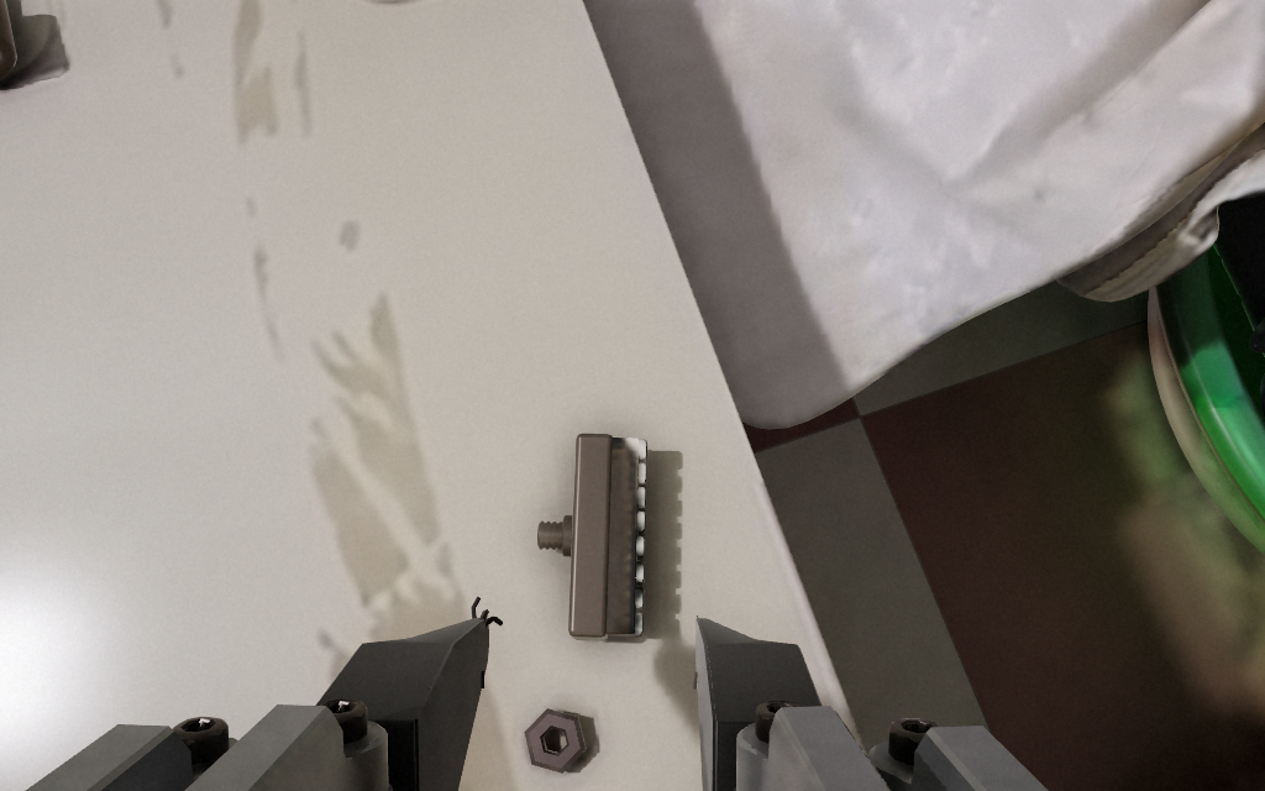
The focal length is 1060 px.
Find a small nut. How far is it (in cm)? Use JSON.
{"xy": [541, 754], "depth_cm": 20.4}
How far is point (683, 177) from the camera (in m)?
0.32
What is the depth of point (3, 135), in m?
0.25
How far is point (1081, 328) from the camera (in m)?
0.60
